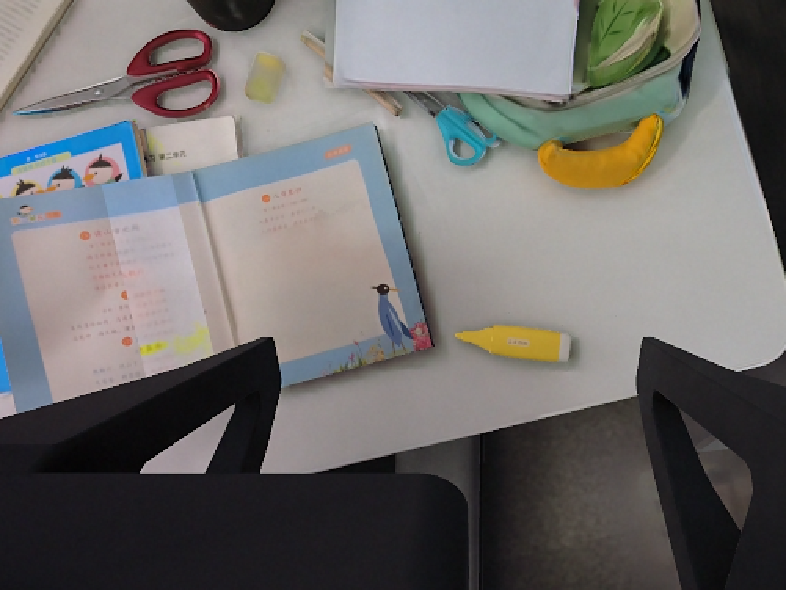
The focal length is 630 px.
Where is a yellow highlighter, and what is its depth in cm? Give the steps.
Pixel: (538, 341)
Edge pixels: (455, 335), (570, 348)
Apparent span = sqrt((570 - 455)**2 + (348 - 335)**2) = 116 px
Actual span ~ 10.1 cm
Distance = focal length * actual span / apparent span = 630 * 10.1 / 116 = 54.9 cm
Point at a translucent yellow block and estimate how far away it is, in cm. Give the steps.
Pixel: (264, 65)
Edge pixels: (257, 101), (272, 55)
Apparent span = sqrt((272 - 257)**2 + (101 - 55)**2) = 48 px
Actual span ~ 4.4 cm
Distance = focal length * actual span / apparent span = 630 * 4.4 / 48 = 57.8 cm
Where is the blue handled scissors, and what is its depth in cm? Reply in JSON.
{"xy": [454, 129], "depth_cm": 57.1}
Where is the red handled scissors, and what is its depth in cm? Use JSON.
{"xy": [143, 69], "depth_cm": 57.8}
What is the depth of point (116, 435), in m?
0.09
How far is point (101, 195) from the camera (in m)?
0.54
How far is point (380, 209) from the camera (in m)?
0.56
